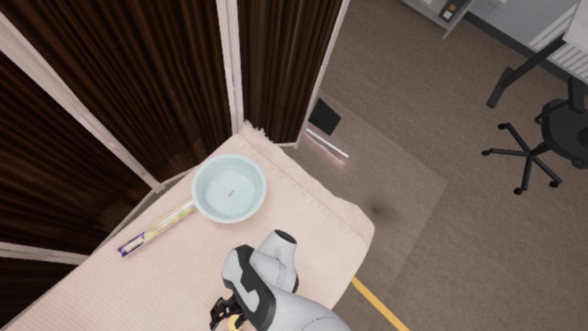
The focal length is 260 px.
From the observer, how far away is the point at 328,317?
395mm

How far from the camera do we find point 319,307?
1.379 ft

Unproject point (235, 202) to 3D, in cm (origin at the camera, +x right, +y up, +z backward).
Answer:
(-22.0, -14.0, -99.7)

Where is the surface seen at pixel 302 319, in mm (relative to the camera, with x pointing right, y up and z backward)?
(13, -230, -395)

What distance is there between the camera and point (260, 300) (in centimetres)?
44.2

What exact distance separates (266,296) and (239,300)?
0.087m

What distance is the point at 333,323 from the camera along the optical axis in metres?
0.379

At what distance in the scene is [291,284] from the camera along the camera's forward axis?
604mm

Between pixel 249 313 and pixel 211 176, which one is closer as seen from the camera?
pixel 249 313

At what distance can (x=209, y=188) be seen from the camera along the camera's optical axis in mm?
1006

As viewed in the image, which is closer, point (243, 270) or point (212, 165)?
point (243, 270)

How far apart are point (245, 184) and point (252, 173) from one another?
0.188 ft

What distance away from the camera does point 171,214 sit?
0.914 m

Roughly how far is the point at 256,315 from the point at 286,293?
0.058 meters

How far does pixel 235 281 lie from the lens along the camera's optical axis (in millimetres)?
532

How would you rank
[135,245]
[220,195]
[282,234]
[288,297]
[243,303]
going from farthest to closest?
1. [220,195]
2. [135,245]
3. [282,234]
4. [243,303]
5. [288,297]

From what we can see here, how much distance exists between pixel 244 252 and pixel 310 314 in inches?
8.98
